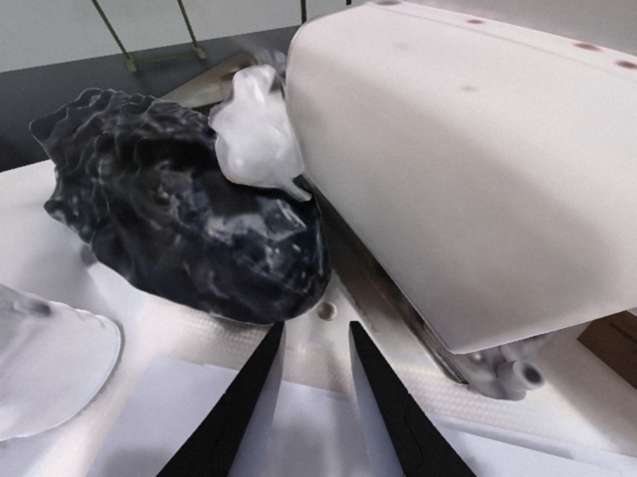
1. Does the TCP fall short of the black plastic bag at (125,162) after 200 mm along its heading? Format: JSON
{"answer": false}
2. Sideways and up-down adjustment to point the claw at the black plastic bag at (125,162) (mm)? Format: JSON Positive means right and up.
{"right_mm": -137, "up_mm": 61}
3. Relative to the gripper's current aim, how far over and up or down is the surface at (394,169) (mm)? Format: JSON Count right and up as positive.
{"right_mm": 30, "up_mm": 69}
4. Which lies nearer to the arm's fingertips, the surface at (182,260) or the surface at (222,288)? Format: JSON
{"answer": "surface at (222,288)"}
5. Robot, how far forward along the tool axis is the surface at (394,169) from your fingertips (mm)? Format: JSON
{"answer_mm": 18}
